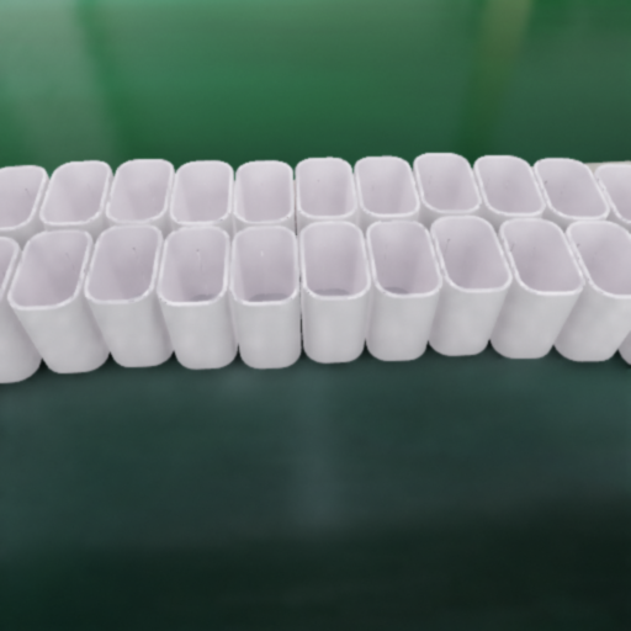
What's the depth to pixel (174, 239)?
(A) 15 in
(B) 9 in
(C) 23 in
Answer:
(B) 9 in
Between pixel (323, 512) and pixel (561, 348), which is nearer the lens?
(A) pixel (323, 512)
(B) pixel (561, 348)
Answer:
(A) pixel (323, 512)
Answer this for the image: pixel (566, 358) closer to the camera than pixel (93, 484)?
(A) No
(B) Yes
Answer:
(A) No
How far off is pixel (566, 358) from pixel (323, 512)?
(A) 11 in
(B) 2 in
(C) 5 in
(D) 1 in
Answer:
(C) 5 in
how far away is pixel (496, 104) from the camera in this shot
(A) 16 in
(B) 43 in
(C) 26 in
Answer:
(A) 16 in
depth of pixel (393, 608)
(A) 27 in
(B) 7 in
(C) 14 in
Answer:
(B) 7 in
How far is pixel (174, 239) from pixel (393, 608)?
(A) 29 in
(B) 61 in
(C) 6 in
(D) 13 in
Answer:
(C) 6 in
